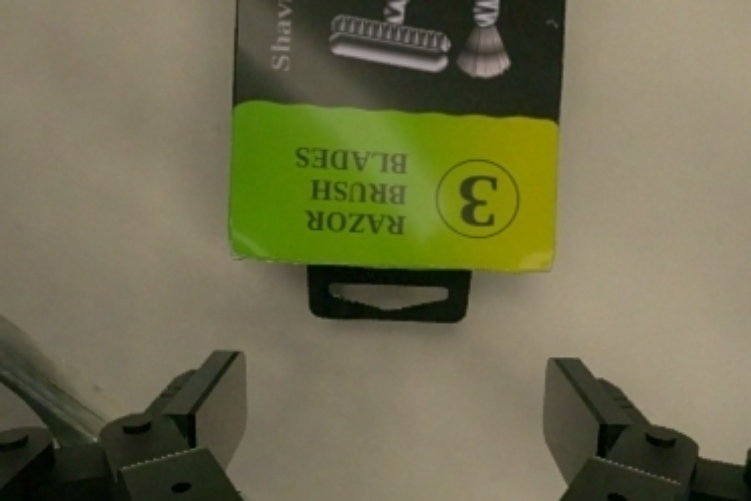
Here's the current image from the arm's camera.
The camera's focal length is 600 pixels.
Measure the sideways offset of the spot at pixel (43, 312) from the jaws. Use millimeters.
137 millimeters to the left
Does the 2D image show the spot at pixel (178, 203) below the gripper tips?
no
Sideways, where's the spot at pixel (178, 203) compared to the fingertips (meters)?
0.084 meters to the left
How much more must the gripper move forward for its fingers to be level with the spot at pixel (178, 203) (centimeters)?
8.8 centimeters
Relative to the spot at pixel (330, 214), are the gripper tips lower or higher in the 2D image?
lower
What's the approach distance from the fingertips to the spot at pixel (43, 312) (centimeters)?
8.0 centimeters
